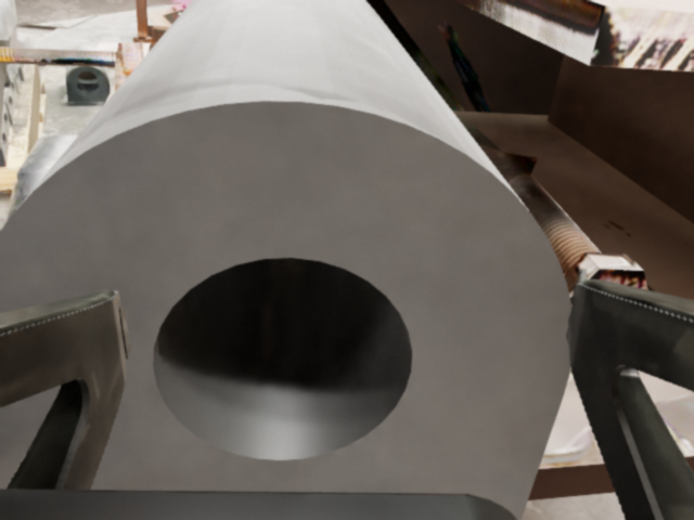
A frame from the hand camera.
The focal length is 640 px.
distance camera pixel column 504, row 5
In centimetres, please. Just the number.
26.0
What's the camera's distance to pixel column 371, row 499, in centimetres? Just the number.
3.1
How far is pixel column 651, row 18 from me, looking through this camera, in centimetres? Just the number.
19.8
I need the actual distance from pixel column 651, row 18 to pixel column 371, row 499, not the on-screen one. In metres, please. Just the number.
0.210
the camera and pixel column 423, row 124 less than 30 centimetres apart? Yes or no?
Yes.
